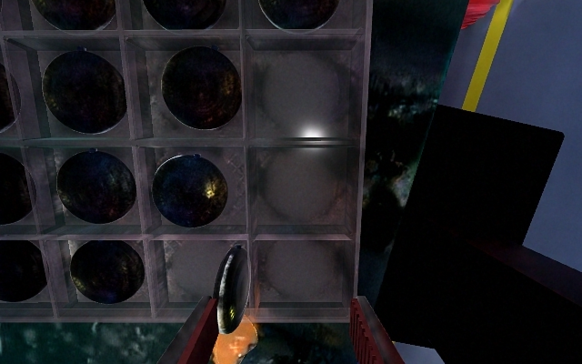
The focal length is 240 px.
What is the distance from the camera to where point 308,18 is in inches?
5.04

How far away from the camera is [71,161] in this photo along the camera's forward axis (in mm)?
141

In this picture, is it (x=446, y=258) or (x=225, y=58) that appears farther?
(x=446, y=258)

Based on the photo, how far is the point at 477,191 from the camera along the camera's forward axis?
0.535 meters

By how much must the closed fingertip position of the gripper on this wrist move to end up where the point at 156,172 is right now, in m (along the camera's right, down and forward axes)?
(-0.076, -0.069, 0.020)

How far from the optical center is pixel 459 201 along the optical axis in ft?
1.770

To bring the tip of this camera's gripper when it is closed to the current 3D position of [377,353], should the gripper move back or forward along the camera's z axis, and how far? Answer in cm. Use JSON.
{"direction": "back", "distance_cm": 3.8}

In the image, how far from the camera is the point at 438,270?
308mm

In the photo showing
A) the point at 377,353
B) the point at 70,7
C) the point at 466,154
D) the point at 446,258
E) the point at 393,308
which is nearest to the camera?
the point at 377,353

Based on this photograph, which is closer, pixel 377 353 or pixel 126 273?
pixel 377 353

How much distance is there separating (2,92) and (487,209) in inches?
29.09

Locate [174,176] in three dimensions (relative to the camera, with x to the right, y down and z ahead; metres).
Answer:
(-0.068, -0.003, 0.141)

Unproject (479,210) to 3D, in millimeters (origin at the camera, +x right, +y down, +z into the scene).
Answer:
(426, 65, 542)

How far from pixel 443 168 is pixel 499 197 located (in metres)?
0.148

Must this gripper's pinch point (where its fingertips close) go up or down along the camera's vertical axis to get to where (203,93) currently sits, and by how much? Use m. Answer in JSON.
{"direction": "up", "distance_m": 0.113}

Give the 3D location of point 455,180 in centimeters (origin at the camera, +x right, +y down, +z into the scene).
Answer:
(36.3, -0.3, 53.1)

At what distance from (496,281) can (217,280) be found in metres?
0.262

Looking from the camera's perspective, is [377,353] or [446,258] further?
[446,258]

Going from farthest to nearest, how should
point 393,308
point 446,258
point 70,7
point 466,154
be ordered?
point 393,308, point 466,154, point 446,258, point 70,7

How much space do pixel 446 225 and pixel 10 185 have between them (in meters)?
0.463

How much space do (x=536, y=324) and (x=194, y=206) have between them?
27.4 cm

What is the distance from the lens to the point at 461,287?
0.268 meters

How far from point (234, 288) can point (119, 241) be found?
0.284 ft

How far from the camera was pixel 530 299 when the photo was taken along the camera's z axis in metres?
0.198

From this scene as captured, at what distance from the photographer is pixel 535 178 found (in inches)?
20.89

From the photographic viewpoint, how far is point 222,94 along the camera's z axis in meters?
0.133

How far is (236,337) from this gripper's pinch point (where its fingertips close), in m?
0.076
